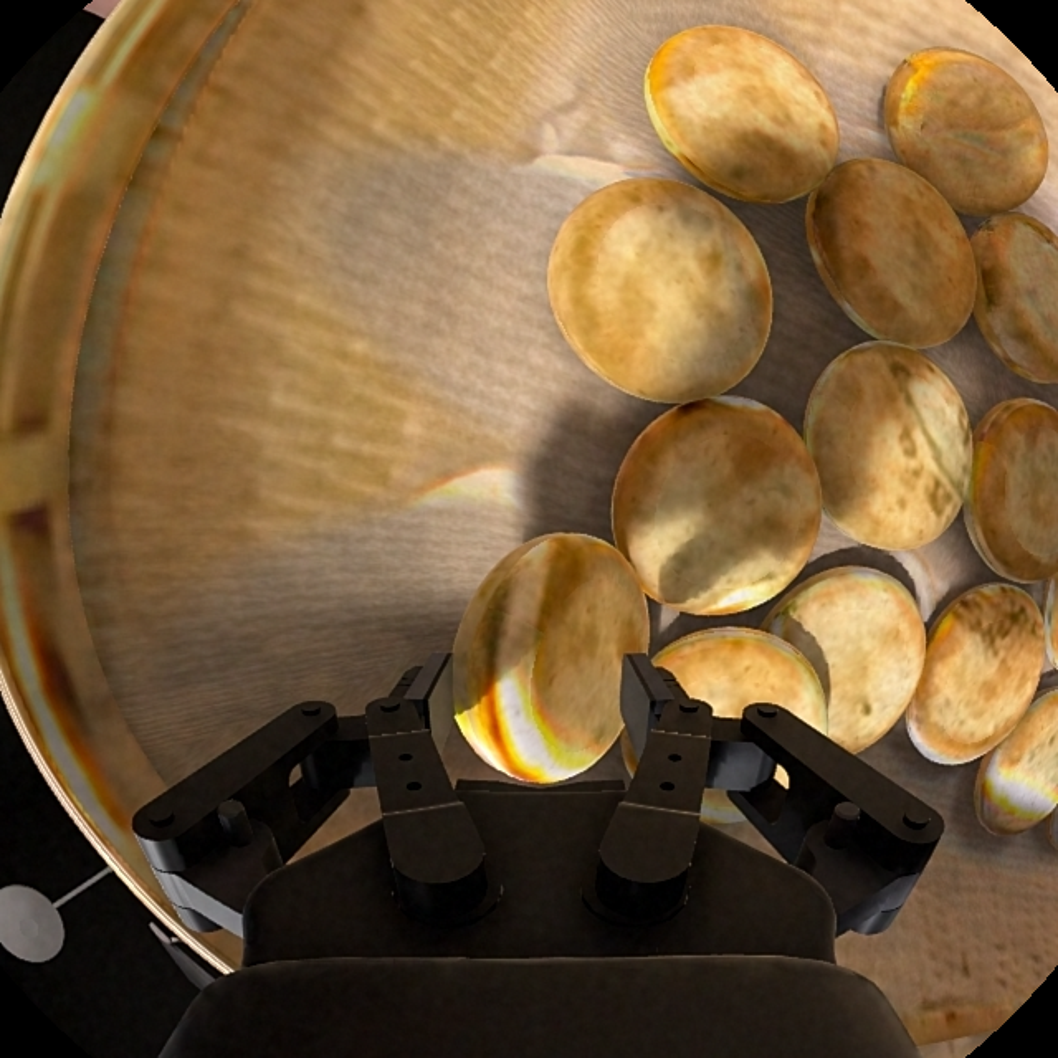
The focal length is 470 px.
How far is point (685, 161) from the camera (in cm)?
15.1
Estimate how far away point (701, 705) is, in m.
0.10
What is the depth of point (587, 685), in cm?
16.1
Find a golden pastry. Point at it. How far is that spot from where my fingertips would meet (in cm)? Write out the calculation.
Where the fingertips would meet: at (538, 685), depth ≈ 14.5 cm
Golden pastry: at (509, 632), depth ≈ 13.7 cm
Forward = object depth − fingertip depth = 13.7 − 14.5 = -0.8 cm
Right of the fingertips ≈ -0.9 cm
Down from the fingertips ≈ -1.9 cm
Total distance = √(forward² + right² + down²) = √((-0.8)² + (-0.9)² + (-1.9)²) = 2.2 cm
